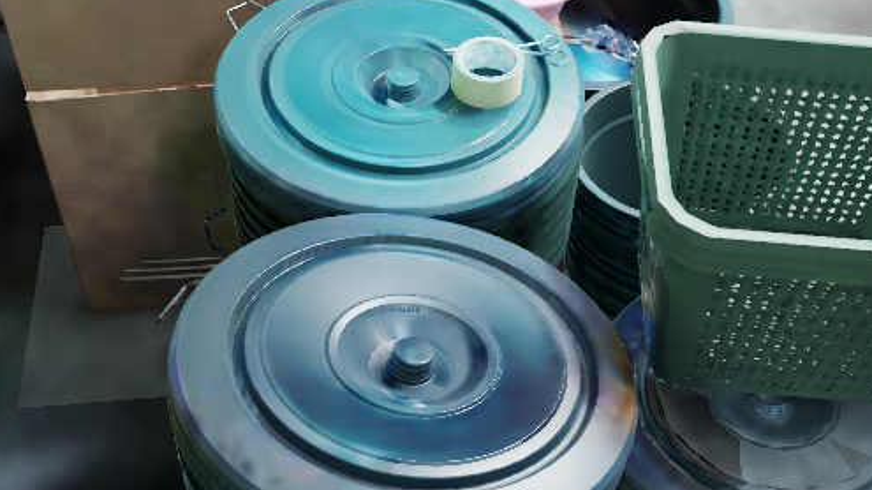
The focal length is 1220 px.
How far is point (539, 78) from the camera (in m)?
1.700
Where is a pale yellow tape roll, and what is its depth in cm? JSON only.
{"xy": [476, 85], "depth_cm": 160.7}
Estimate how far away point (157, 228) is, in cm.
219.7
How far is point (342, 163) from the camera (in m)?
1.570
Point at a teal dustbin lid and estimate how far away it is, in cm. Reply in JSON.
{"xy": [277, 122], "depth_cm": 162.2}
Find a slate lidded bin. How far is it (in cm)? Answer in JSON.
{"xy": [476, 478], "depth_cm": 118.3}
